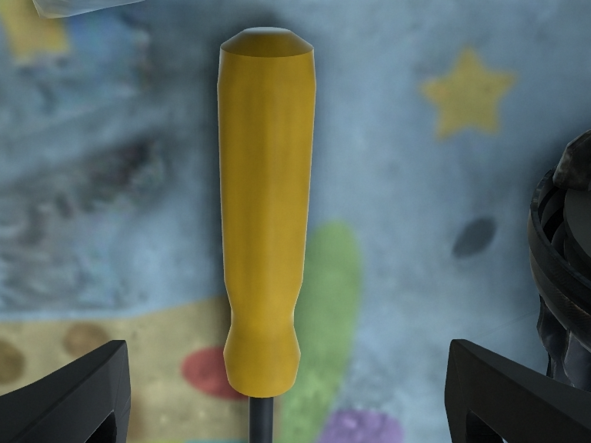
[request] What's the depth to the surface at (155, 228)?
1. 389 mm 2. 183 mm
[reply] 2
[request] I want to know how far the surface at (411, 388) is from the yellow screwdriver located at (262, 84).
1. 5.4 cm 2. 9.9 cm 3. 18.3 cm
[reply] 2
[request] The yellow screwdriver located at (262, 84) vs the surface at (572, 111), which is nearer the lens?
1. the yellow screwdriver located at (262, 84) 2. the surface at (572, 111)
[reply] 1
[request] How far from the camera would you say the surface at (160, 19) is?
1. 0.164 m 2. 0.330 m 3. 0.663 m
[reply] 1
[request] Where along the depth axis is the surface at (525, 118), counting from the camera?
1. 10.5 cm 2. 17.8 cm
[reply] 2
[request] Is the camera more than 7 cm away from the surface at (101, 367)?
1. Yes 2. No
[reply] 1
